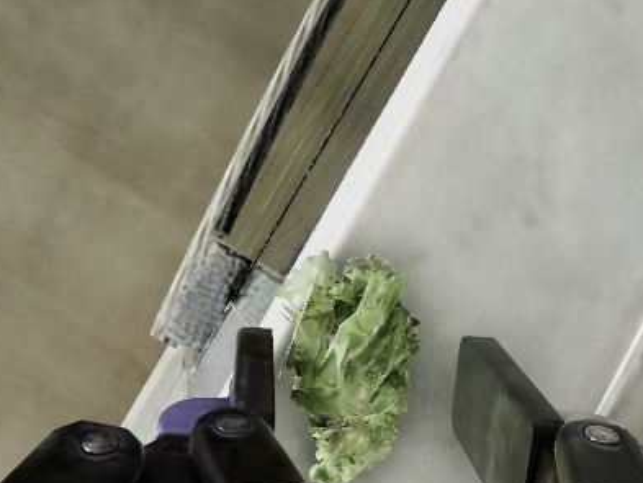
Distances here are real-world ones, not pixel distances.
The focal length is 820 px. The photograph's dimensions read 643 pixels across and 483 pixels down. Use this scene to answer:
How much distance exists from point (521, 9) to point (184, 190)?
0.943 m

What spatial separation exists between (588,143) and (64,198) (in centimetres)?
97.5

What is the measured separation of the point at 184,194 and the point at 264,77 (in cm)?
19.7

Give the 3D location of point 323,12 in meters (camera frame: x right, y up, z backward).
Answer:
(0.001, 0.119, -0.420)

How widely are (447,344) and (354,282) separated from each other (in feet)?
0.122

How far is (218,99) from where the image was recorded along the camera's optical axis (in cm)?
111.6

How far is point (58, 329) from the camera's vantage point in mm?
1079

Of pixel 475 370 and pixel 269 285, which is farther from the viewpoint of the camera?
pixel 269 285

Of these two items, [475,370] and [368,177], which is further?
[368,177]

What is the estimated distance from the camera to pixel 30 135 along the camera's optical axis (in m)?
1.073

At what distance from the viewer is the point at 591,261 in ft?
0.646

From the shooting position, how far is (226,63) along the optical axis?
1118mm

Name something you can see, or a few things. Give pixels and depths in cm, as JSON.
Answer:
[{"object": "leafy green vegetable", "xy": [364, 372], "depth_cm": 16.5}]

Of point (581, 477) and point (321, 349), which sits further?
point (321, 349)

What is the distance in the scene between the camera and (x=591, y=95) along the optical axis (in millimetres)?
197

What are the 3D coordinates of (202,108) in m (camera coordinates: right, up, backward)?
(-0.165, 0.183, -1.112)

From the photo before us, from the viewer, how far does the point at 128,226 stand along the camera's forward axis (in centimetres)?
109.5

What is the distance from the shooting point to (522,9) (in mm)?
194
